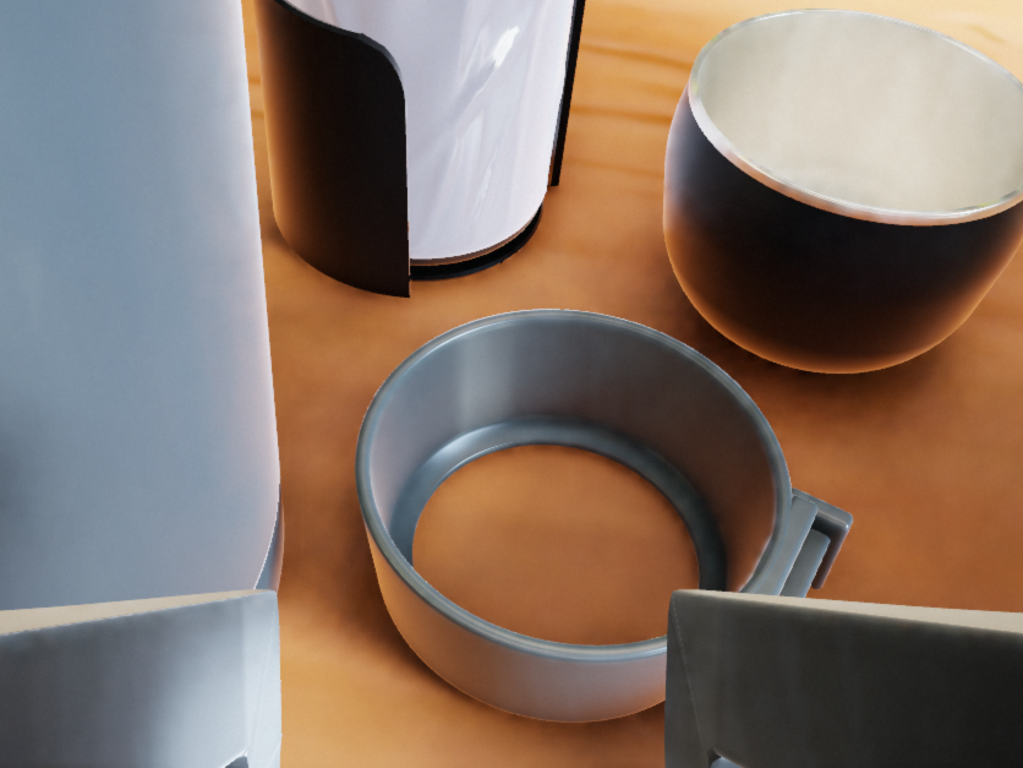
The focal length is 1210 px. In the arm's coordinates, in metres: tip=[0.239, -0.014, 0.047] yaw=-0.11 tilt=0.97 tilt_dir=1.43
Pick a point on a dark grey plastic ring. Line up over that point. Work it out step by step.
Dark grey plastic ring: pixel (657, 385)
Spot straight below the gripper: below the image
Error right in the image ~ 0.044 m
Error up in the image ~ 0.113 m
Image right, in the arm's axes = (cos(yaw), sin(yaw)) = (cos(-0.11), sin(-0.11)) = (0.994, -0.110)
Image up, in the arm's axes = (-sin(yaw), cos(yaw)) = (0.110, 0.994)
Move = error right * image right + error up * image up = 0.044 * (0.994, -0.110) + 0.113 * (0.110, 0.994) = (0.056, 0.107) m
New position = tip + move = (0.239, -0.014) + (0.056, 0.107) = (0.295, 0.093) m
Length of the move = sqrt(0.056**2 + 0.107**2) = 0.121 m
Lined up already (within 0.02 m)? 0.121 >= 0.02, so no
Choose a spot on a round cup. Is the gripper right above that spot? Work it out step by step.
Round cup: pixel (833, 143)
Spot straight below the gripper: below the image
Error right in the image ~ 0.097 m
Error up in the image ~ 0.191 m
Image right, in the arm's axes = (cos(yaw), sin(yaw)) = (cos(-0.11), sin(-0.11)) = (0.994, -0.110)
Image up, in the arm's axes = (-sin(yaw), cos(yaw)) = (0.110, 0.994)
Move = error right * image right + error up * image up = 0.097 * (0.994, -0.110) + 0.191 * (0.110, 0.994) = (0.117, 0.179) m
New position = tip + move = (0.239, -0.014) + (0.117, 0.179) = (0.356, 0.165) m
Length of the move = sqrt(0.117**2 + 0.179**2) = 0.214 m
Lined up (within 0.02 m)? 0.214 >= 0.02, so no
